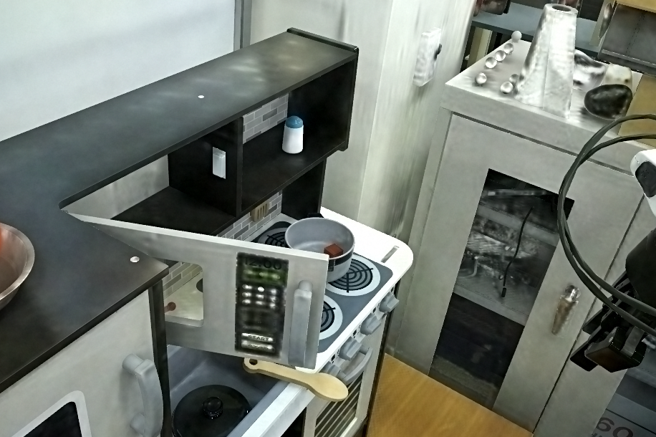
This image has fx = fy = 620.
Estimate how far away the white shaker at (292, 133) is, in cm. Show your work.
Real size: about 6.2 cm
Edge pixels: (292, 116), (292, 153)
Apparent size = 153 - 116 = 37 px
Depth = focal length * real size / apparent size = 620 * 6.2 / 37 = 103.9 cm
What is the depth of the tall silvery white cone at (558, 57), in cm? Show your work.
Real size: about 19.9 cm
Edge pixels: (540, 106), (576, 9)
Apparent size = sqrt((576 - 540)^2 + (106 - 9)^2) = 103 px
Depth = focal length * real size / apparent size = 620 * 19.9 / 103 = 119.8 cm
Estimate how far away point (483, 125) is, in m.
1.35
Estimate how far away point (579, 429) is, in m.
1.55
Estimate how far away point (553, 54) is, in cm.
124.2
